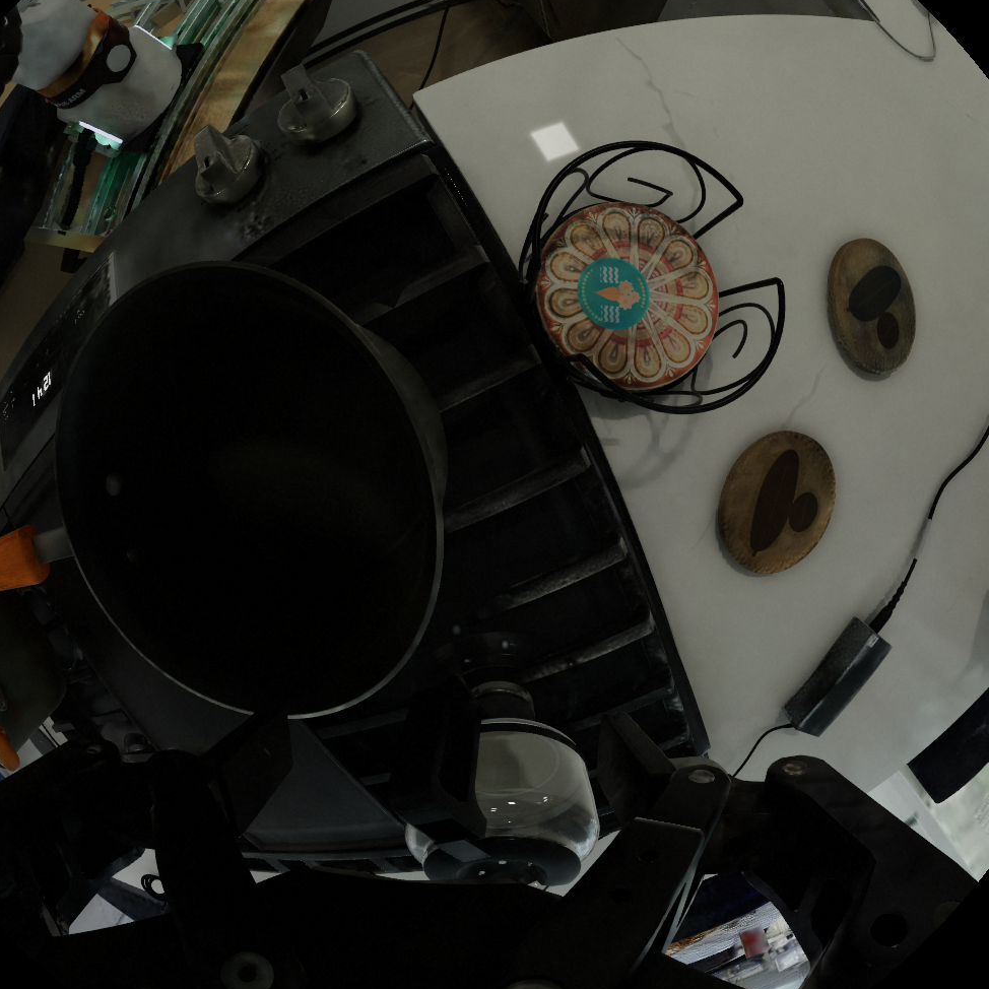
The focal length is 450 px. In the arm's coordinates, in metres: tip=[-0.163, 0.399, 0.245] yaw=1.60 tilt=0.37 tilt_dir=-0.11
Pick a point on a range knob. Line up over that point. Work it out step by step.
Range knob: pixel (323, 99)
Spot straight below the gripper: (472, 521)
Offset right in the image ≈ -0.084 m
Offset up in the image ≈ 0.266 m
Image right, in the arm's axes = (cos(yaw), sin(yaw)) = (cos(1.60), sin(1.60)) = (-0.029, 1.000)
Image up, in the arm's axes = (-sin(yaw), cos(yaw)) = (-1.000, -0.029)
Move = offset right · image right + offset up · image up = -0.084 · (-0.029, 1.000) + 0.266 · (-1.000, -0.029) = (-0.264, -0.092) m
New position = tip + move = (-0.163, 0.399) + (-0.264, -0.092) = (-0.427, 0.307) m
Distance to move = √((-0.264)² + (-0.092)²) = 0.280 m
Lined up to begin with (within 0.02 m)? 0.280 ≥ 0.02, so no
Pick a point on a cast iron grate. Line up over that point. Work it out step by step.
Cast iron grate: pixel (644, 625)
Spot straight below the gripper: (472, 521)
Offset right in the image ≈ 0.110 m
Offset up in the image ≈ -0.050 m
Image right, in the arm's axes = (cos(yaw), sin(yaw)) = (cos(1.60), sin(1.60)) = (-0.029, 1.000)
Image up, in the arm's axes = (-sin(yaw), cos(yaw)) = (-1.000, -0.029)
Move = offset right · image right + offset up · image up = 0.110 · (-0.029, 1.000) + (-0.050) · (-1.000, -0.029) = (0.047, 0.111) m
New position = tip + move = (-0.163, 0.399) + (0.047, 0.111) = (-0.116, 0.510) m
Distance to move = √(0.047² + 0.111²) = 0.121 m
Lined up to begin with (within 0.02 m)? 0.121 ≥ 0.02, so no
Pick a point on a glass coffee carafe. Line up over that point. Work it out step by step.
Glass coffee carafe: pixel (504, 823)
Spot straight below the gripper: (472, 521)
Offset right in the image ≈ 0.024 m
Offset up in the image ≈ -0.127 m
Image right, in the arm's axes = (cos(yaw), sin(yaw)) = (cos(1.60), sin(1.60)) = (-0.029, 1.000)
Image up, in the arm's axes = (-sin(yaw), cos(yaw)) = (-1.000, -0.029)
Move = offset right · image right + offset up · image up = 0.024 · (-0.029, 1.000) + (-0.127) · (-1.000, -0.029) = (0.126, 0.028) m
New position = tip + move = (-0.163, 0.399) + (0.126, 0.028) = (-0.037, 0.427) m
Distance to move = √(0.126² + 0.028²) = 0.129 m
Lined up to begin with (within 0.02 m)? 0.129 ≥ 0.02, so no
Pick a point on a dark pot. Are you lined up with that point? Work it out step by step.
Dark pot: pixel (298, 448)
Spot straight below the gripper: (472, 521)
Offset right in the image ≈ -0.093 m
Offset up in the image ≈ 0.058 m
Image right, in the arm's axes = (cos(yaw), sin(yaw)) = (cos(1.60), sin(1.60)) = (-0.029, 1.000)
Image up, in the arm's axes = (-sin(yaw), cos(yaw)) = (-1.000, -0.029)
Move = offset right · image right + offset up · image up = -0.093 · (-0.029, 1.000) + 0.058 · (-1.000, -0.029) = (-0.055, -0.095) m
New position = tip + move = (-0.163, 0.399) + (-0.055, -0.095) = (-0.218, 0.304) m
Distance to move = √((-0.055)² + (-0.095)²) = 0.110 m
Lined up (within 0.02 m)? 0.110 ≥ 0.02, so no
